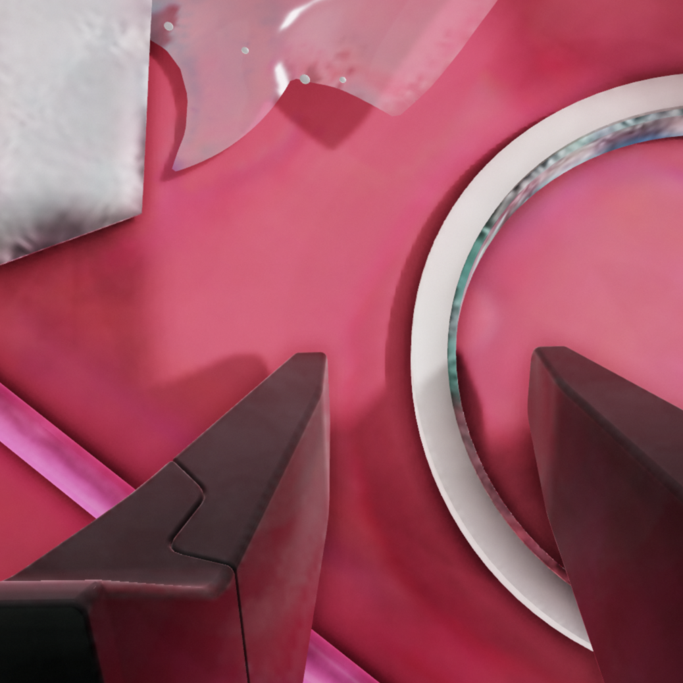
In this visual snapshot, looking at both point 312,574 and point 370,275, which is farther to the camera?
point 370,275

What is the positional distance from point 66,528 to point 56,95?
0.218ft

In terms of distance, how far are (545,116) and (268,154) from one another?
0.045m

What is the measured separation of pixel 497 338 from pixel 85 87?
75 millimetres

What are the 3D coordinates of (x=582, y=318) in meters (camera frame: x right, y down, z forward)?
(0.037, -0.003, 0.129)

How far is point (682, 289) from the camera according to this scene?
130 mm

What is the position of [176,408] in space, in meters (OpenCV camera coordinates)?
(-0.025, 0.010, 0.129)

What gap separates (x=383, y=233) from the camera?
13.3 cm

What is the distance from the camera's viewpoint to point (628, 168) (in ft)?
0.439

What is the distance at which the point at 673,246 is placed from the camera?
0.430 feet

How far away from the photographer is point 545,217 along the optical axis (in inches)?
5.23

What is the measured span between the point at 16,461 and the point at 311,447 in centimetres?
6.3

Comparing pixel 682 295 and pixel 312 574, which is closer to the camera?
pixel 312 574

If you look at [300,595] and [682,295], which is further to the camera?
[682,295]

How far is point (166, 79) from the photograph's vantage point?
5.53 inches

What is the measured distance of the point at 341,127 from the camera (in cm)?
13.7

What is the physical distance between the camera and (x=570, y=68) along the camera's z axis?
13.8 centimetres
